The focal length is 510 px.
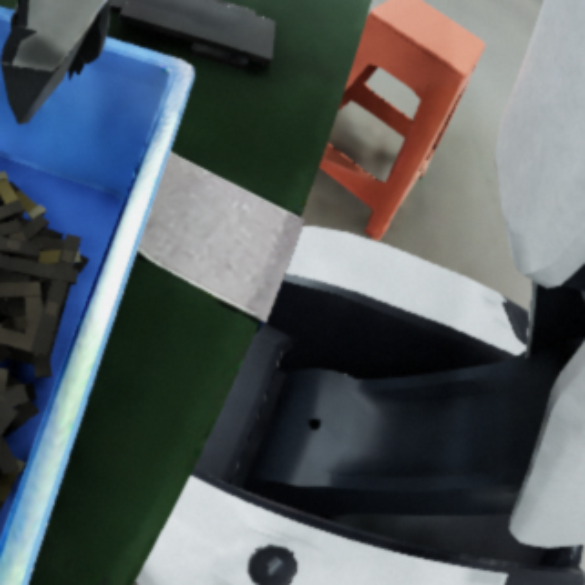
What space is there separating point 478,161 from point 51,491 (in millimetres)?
1739

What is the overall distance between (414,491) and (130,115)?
0.549 m

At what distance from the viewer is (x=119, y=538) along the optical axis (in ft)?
0.416

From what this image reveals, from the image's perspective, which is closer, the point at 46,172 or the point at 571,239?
the point at 46,172

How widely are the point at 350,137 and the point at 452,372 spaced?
95.3 cm

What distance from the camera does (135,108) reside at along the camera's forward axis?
0.145 meters

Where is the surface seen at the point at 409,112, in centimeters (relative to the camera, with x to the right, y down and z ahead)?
(40.6, -57.7, 161.5)

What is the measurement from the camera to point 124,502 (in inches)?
5.20

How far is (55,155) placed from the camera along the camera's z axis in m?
0.162

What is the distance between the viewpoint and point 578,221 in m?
0.206

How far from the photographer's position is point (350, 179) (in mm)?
1190

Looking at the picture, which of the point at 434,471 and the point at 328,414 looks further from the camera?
the point at 328,414

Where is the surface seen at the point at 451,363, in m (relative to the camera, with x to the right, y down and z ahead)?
(0.231, 0.113, 0.733)

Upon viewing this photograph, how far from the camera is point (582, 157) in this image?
19.4 centimetres

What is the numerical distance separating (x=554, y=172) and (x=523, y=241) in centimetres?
4.1

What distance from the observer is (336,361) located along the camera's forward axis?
791mm

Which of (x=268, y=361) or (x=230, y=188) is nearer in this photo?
(x=230, y=188)
